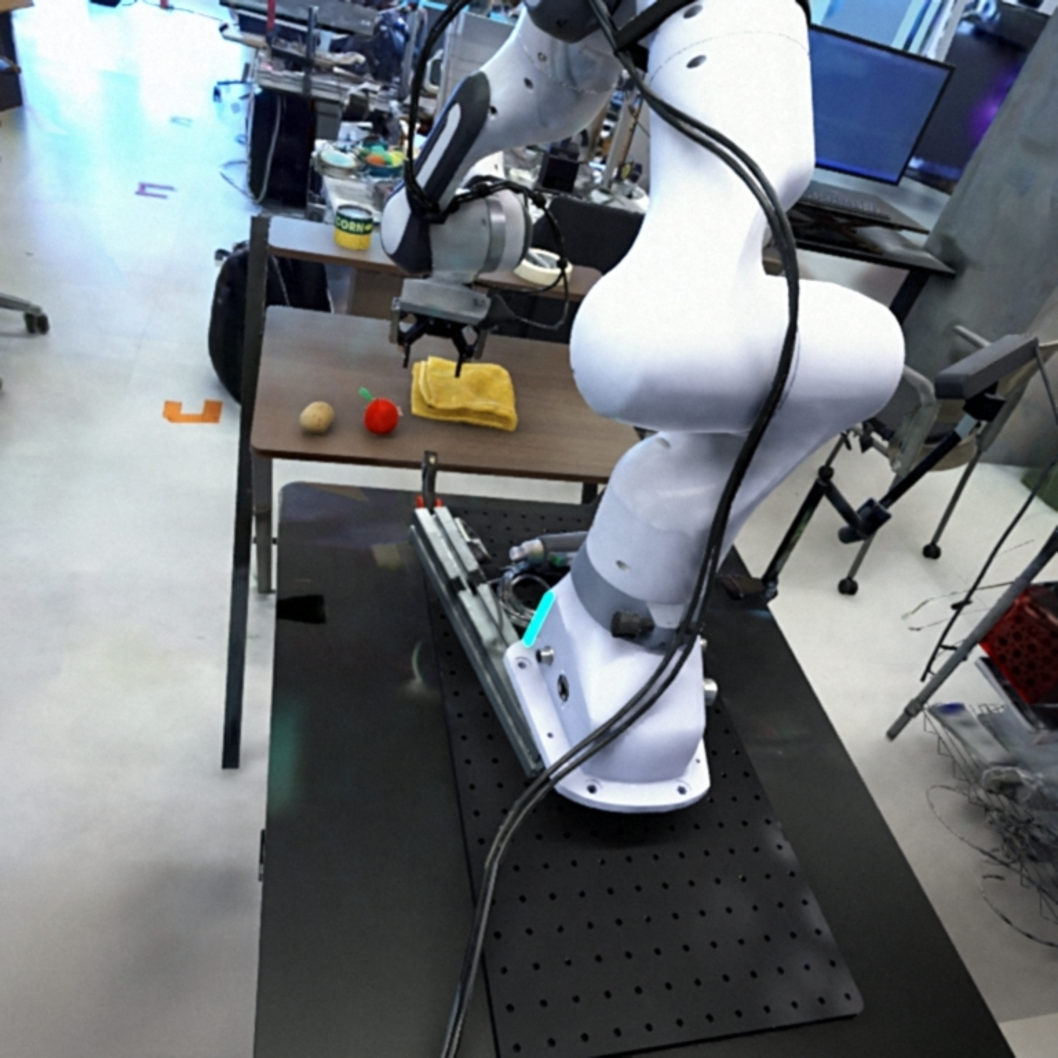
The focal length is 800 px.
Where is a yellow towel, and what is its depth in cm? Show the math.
Location: (477, 400)
Edge pixels: (412, 383), (515, 399)
Size in the image = √((515 − 412)² + (399 − 383)²) = 104 px
Physical size ≈ 17.5 cm
Distance from the camera = focal length × physical size / size in the image = 800 × 17.5 / 104 = 134.6 cm
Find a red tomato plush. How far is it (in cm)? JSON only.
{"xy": [386, 419], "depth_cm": 118.0}
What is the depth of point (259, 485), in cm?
131.4
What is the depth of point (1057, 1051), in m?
1.466
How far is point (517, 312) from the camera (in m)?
2.277
